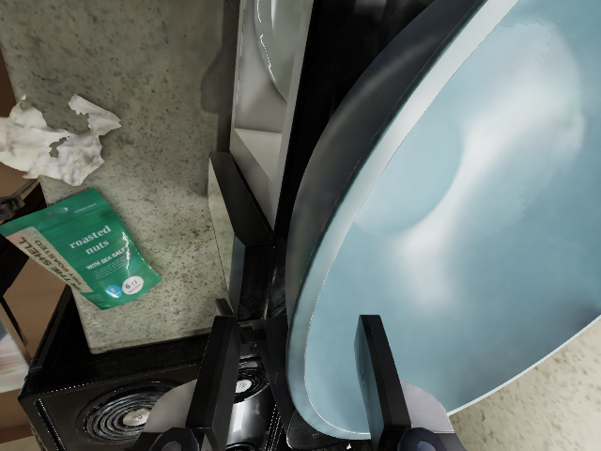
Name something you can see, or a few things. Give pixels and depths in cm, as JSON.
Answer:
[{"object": "crumpled paper tissue", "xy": [16, 134], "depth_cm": 34.2}]

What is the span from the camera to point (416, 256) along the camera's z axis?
10.99 inches

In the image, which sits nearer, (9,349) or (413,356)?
(413,356)

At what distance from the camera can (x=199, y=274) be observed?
1.832 ft

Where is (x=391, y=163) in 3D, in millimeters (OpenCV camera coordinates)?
(73, -50, 225)

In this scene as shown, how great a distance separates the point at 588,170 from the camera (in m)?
0.221

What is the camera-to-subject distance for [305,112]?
0.595 ft

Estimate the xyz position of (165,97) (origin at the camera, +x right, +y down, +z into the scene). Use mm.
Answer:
(-188, -179, 384)

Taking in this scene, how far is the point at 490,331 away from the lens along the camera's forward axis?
0.835ft

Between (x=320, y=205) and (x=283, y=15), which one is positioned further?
(x=283, y=15)

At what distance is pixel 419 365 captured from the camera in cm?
23.7

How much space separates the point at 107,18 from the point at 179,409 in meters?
0.430

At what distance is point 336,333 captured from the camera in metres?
0.209

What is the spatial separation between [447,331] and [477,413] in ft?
1.012

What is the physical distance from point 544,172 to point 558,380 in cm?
28.3

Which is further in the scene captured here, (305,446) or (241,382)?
(241,382)

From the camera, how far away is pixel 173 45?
35.8 cm

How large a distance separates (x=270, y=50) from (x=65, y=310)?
2.396 ft
